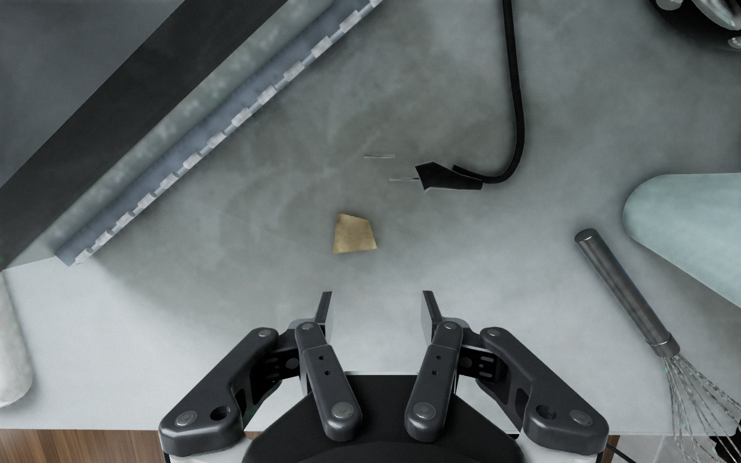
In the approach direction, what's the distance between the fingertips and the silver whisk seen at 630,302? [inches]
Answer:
2.1 inches
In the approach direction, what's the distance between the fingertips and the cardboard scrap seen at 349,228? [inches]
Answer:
2.8 inches
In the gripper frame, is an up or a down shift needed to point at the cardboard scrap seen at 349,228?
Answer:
up
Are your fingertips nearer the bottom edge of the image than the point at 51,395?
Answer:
no
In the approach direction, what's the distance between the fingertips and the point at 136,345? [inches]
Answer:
2.8 inches
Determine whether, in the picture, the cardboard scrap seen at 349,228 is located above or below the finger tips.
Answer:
above
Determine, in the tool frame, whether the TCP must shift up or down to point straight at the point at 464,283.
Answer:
down
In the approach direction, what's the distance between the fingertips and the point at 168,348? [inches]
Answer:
2.8 inches
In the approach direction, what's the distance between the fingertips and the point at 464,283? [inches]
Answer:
2.9 inches
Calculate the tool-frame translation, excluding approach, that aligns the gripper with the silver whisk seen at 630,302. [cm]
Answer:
right: 20.2 centimeters, then down: 2.8 centimeters
